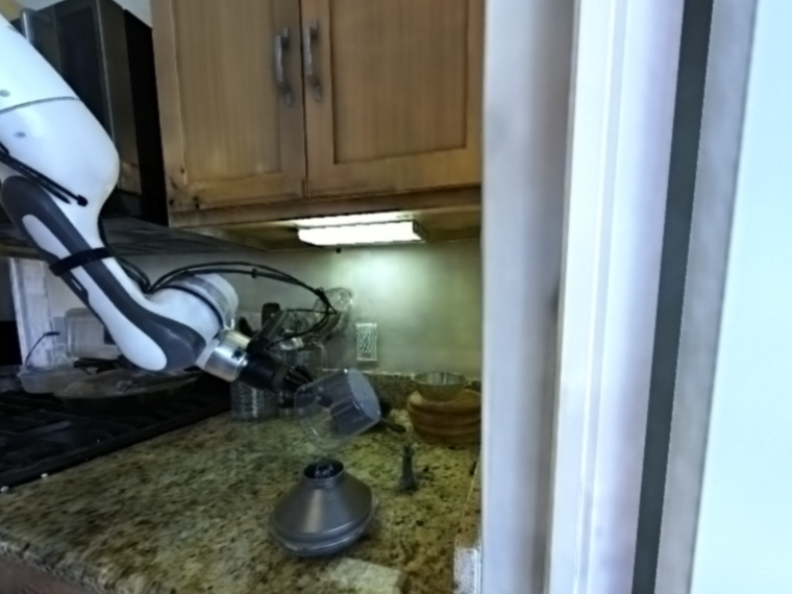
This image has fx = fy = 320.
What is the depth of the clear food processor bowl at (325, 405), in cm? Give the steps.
Actual span ≈ 14.7 cm
Opposite edges: (301, 427), (373, 390)
Apparent span = √((373 - 301)² + (427 - 390)²) = 81 px
Distance from the camera = focal length · actual span / apparent span = 320 · 14.7 / 81 = 58.1 cm
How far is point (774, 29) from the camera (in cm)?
14.9
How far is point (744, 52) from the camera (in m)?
0.156
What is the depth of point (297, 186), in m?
0.612
